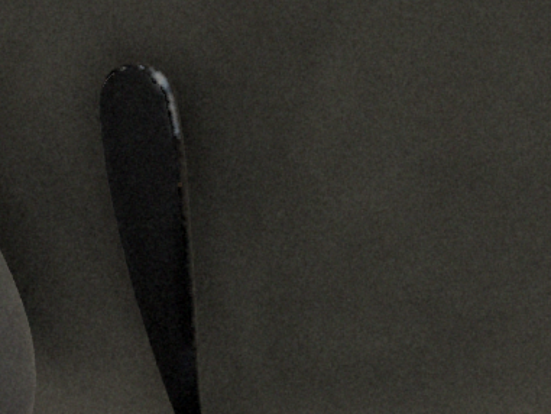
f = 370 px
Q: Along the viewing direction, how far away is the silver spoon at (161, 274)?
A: 5.9 centimetres.
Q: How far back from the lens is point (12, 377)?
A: 7.0 centimetres.
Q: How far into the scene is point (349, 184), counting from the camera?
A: 6.7 centimetres.
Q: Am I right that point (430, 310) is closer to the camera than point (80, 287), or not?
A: Yep.
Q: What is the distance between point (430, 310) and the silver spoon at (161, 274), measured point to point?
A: 5.9 centimetres.
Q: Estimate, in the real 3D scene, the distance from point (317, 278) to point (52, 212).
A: 7.2 centimetres.
